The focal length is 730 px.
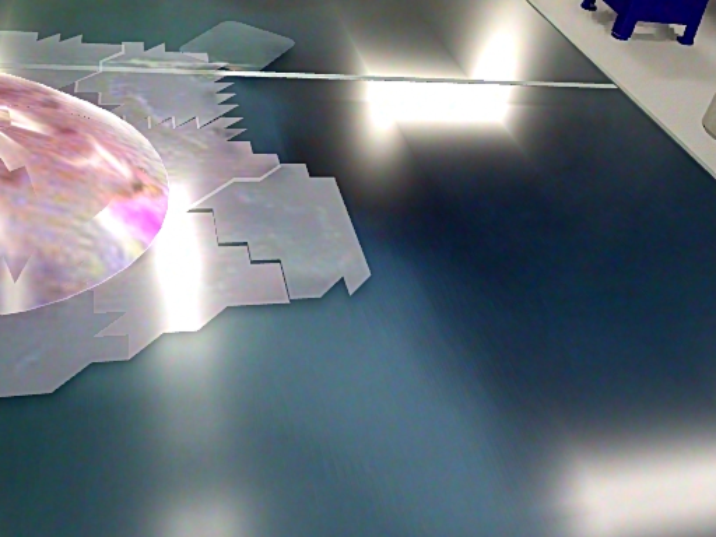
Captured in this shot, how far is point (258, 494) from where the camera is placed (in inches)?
4.37

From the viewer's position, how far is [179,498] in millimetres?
108

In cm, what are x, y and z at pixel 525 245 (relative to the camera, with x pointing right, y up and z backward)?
(3.9, 0.5, -17.1)

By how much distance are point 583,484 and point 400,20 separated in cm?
19.6

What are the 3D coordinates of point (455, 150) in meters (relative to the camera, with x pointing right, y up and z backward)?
(0.027, 0.032, -0.201)

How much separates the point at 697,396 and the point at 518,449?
42 millimetres

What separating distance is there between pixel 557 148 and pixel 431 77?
0.049 m

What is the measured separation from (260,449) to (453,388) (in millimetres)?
38

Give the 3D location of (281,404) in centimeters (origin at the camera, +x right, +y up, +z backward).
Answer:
(-1.3, -2.3, -12.5)

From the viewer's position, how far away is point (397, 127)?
0.206m

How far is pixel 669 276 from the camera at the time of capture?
0.561ft

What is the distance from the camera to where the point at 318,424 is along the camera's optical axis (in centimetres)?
12.3

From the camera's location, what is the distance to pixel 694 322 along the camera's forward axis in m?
0.159

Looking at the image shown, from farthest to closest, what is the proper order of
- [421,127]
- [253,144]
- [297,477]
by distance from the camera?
[421,127] > [253,144] > [297,477]

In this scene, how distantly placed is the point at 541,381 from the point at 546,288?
28mm

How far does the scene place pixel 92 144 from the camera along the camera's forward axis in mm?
158

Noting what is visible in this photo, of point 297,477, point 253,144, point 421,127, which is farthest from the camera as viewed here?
point 421,127

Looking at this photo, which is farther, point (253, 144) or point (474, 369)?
point (253, 144)

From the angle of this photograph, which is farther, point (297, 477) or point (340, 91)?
point (340, 91)

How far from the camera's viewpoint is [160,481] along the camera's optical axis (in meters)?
0.110

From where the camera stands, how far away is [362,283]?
152 millimetres

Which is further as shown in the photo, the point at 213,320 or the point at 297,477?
the point at 213,320

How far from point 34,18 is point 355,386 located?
16.7cm
